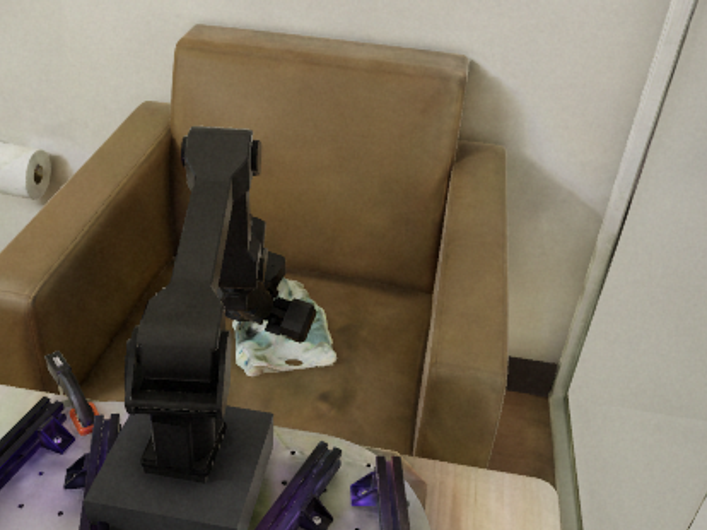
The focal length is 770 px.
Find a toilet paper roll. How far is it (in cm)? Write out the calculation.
Location: (16, 166)
Edges: (12, 196), (20, 145)
Size in the image = sqrt((20 - 12)**2 + (196 - 145)**2) = 52 px
Actual size ~ 11.8 cm
Depth = focal length * actual size / size in the image = 770 * 11.8 / 52 = 174.7 cm
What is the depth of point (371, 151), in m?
1.444
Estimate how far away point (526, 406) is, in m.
1.936
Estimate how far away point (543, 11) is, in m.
1.442
